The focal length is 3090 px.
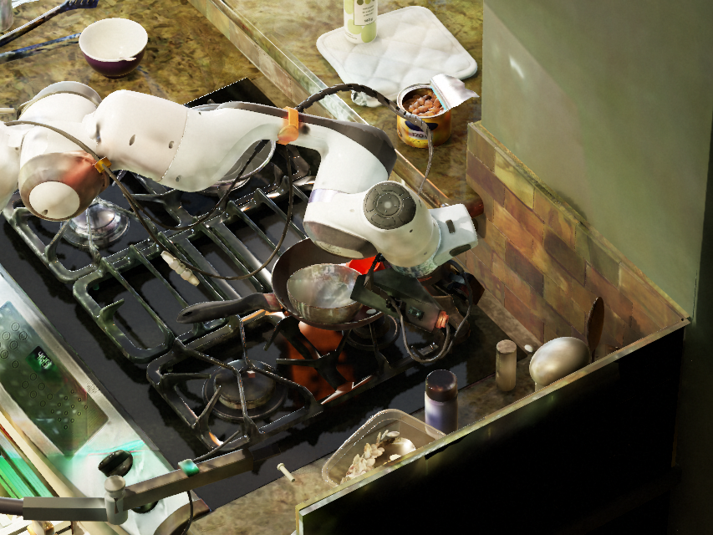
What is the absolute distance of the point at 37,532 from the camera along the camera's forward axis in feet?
14.572

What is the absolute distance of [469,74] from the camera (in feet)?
15.895

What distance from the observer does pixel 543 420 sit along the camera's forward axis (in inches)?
165.74

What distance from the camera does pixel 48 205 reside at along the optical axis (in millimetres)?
4137

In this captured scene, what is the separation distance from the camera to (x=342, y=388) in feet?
14.919

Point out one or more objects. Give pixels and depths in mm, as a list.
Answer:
- orange can [450,90]: 4714 mm
- stove knob [123,463]: 4496 mm
- grate [96,276]: 4735 mm
- silver metal bowl [313,296]: 4627 mm

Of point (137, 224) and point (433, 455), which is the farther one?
point (137, 224)

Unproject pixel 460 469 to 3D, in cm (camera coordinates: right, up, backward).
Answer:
(14.1, -27.2, -416.5)

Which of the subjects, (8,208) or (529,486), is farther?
(8,208)

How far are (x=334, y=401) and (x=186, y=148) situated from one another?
1.832 feet

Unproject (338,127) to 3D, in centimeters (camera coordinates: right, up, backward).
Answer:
(-2.5, 19.3, -425.2)

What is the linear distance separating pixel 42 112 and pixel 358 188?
1.453 ft

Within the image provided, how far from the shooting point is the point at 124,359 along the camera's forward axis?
4.640 m

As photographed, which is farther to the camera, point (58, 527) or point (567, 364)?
point (58, 527)

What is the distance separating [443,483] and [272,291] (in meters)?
0.563

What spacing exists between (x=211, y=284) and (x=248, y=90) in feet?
1.598

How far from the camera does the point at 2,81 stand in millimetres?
5133

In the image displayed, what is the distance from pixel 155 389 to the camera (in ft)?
15.067
